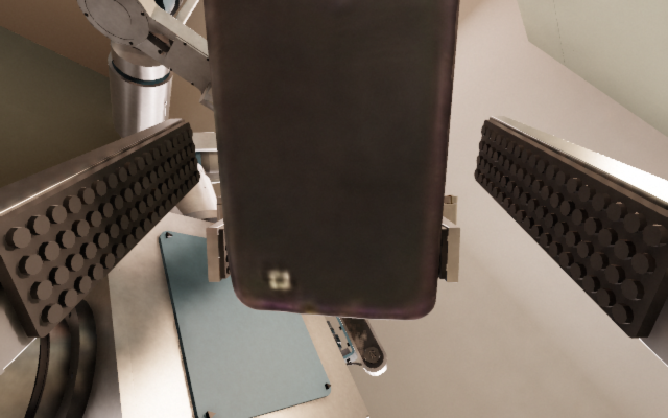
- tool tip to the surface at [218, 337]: 10.9 in.
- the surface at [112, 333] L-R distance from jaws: Left by 6.9 in.
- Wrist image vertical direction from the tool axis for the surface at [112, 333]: Down.
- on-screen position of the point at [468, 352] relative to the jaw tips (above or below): Below.
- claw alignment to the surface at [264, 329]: Left by 3.1 in, then down by 9.9 in.
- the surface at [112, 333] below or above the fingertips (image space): Below.
